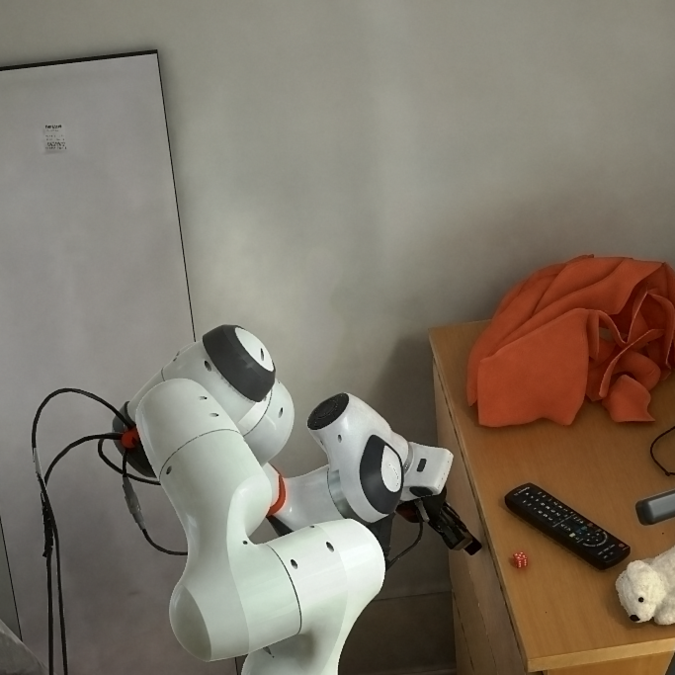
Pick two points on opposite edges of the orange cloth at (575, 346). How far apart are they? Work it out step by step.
Real span ≈ 23.5 cm
Edge pixels: (573, 258), (578, 412)
Span in pixels = √((578 − 573)² + (412 − 258)²) = 154 px
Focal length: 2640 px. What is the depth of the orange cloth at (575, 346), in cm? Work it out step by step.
Distance = focal length × real span ÷ span in pixels = 2640 × 23.5 ÷ 154 = 402.9 cm
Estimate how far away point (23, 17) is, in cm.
377.7
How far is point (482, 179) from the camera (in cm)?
403.1
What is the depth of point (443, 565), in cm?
445.3
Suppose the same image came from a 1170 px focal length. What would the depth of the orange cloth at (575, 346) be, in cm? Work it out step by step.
Distance = focal length × real span ÷ span in pixels = 1170 × 23.5 ÷ 154 = 178.5 cm
